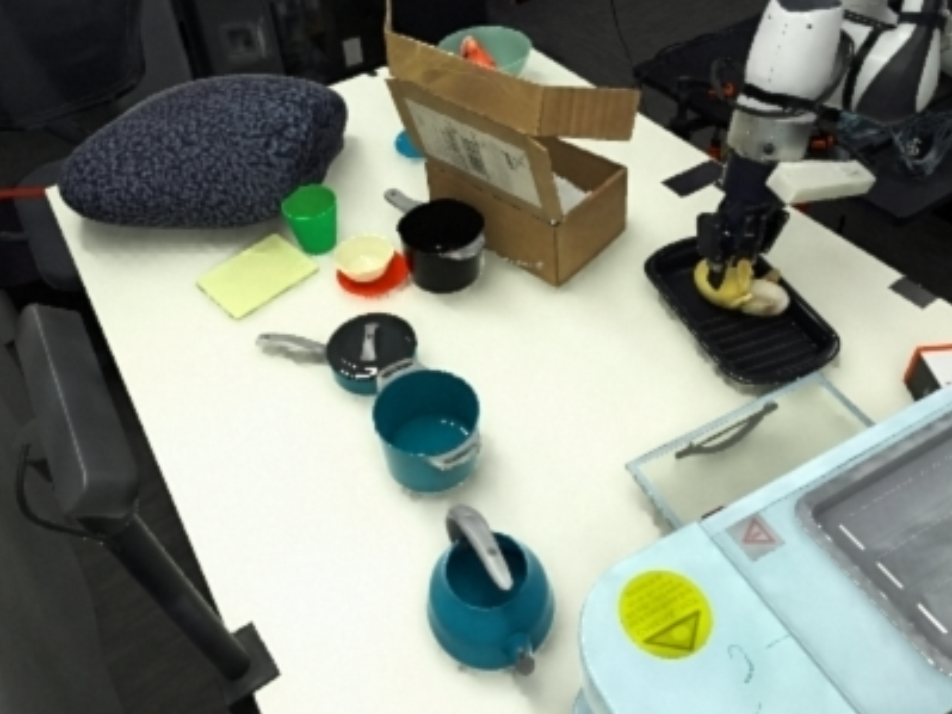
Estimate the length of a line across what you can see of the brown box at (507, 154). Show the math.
Physical size: about 32.9 cm
Edges: (398, 114), (627, 200)
Apparent size = sqrt((627 - 398)^2 + (200 - 114)^2) = 245 px
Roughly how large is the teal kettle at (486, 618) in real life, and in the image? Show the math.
Physical size: about 12.2 cm
Edges: (474, 668), (507, 535)
Apparent size = sqrt((507 - 474)^2 + (668 - 535)^2) = 137 px
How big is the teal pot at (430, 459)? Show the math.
Physical size: about 13.5 cm
Edges: (423, 365), (430, 493)
Apparent size = sqrt((430 - 423)^2 + (493 - 365)^2) = 128 px
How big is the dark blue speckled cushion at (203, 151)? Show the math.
Physical size: about 38.9 cm
Edges: (74, 151), (341, 151)
Apparent size = 341 - 74 = 267 px
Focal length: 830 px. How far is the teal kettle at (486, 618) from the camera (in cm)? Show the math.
Depth = focal length * physical size / apparent size = 830 * 12.2 / 137 = 73.9 cm
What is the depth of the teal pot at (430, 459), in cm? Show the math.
Depth = focal length * physical size / apparent size = 830 * 13.5 / 128 = 87.5 cm
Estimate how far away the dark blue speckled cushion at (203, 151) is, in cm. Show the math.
Depth = focal length * physical size / apparent size = 830 * 38.9 / 267 = 120.9 cm
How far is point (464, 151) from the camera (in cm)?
106.5
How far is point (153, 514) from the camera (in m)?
1.792
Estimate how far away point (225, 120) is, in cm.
118.4
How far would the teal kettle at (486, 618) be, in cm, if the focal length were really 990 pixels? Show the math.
Depth = focal length * physical size / apparent size = 990 * 12.2 / 137 = 88.2 cm
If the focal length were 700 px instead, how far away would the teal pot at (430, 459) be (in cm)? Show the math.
Depth = focal length * physical size / apparent size = 700 * 13.5 / 128 = 73.8 cm
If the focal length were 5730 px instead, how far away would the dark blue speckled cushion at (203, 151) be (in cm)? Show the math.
Depth = focal length * physical size / apparent size = 5730 * 38.9 / 267 = 834.8 cm
